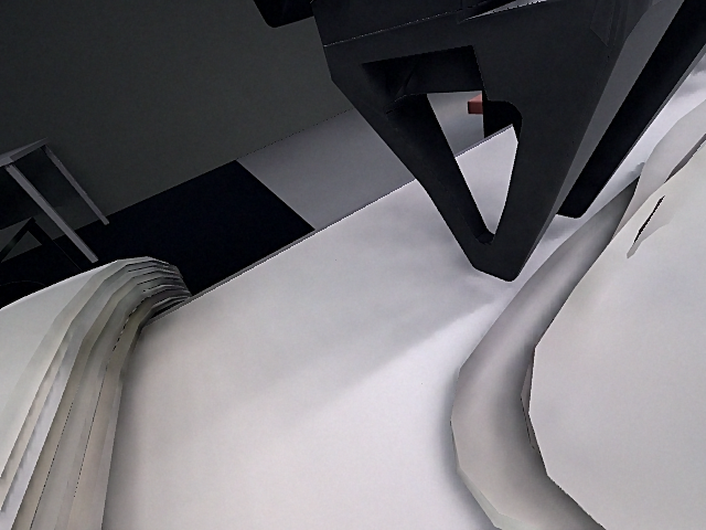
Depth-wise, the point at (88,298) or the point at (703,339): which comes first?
the point at (703,339)

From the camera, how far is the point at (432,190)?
10.1 cm

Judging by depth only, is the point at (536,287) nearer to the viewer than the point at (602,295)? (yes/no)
no

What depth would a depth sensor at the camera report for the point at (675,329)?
6.8 cm

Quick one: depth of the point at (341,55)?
7.9 cm

